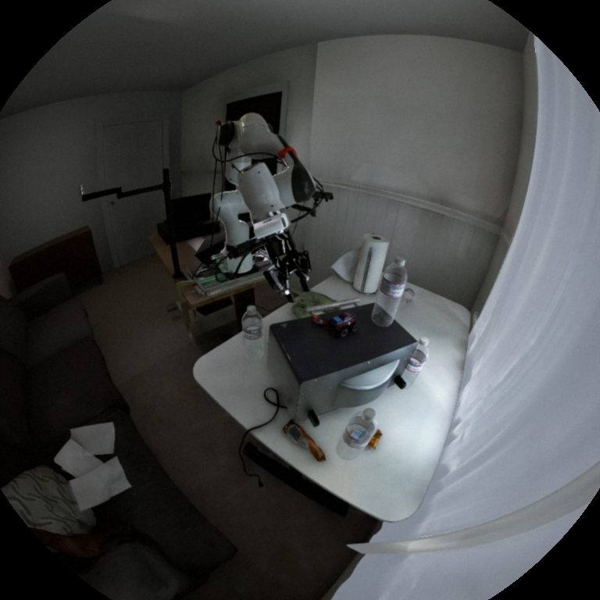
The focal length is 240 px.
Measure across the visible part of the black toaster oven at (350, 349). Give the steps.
Actual size ≈ 38.3 cm
Edges: (275, 382), (402, 327)
Apparent size = √((402 - 275)² + (382 - 327)²) = 138 px
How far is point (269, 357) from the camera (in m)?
0.699
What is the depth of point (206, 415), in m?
1.315
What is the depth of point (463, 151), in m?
1.137
